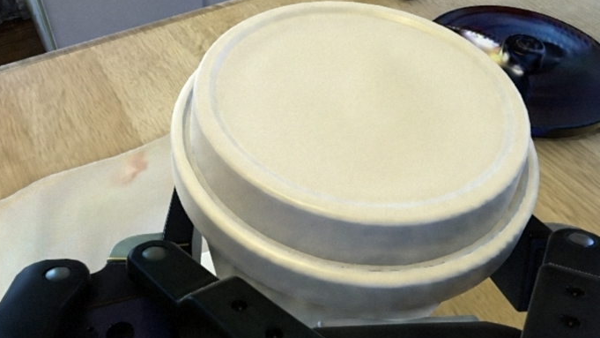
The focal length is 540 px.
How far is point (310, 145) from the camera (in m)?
0.114
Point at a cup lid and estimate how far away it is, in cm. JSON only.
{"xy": [406, 215], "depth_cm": 9.9}
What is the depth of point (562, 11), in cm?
47.7
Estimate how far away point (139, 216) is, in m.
0.310
